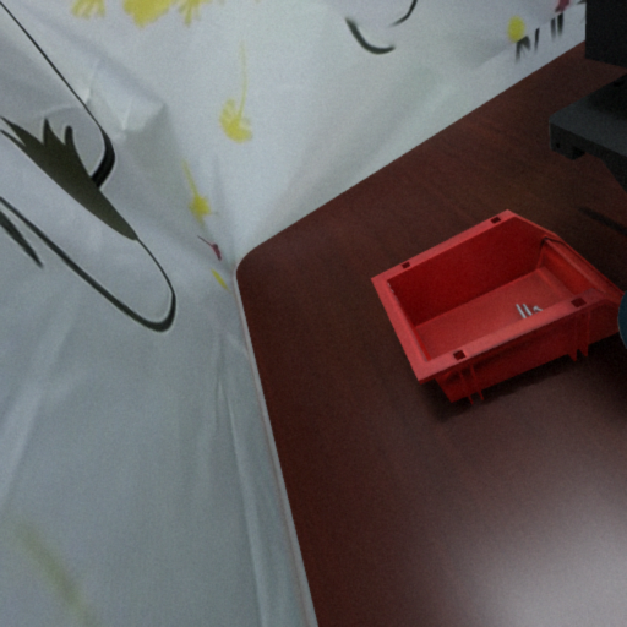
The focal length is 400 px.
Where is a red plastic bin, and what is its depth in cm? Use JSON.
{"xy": [470, 283], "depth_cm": 34.6}
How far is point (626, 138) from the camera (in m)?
0.147
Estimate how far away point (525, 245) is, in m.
0.329
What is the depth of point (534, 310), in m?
0.322
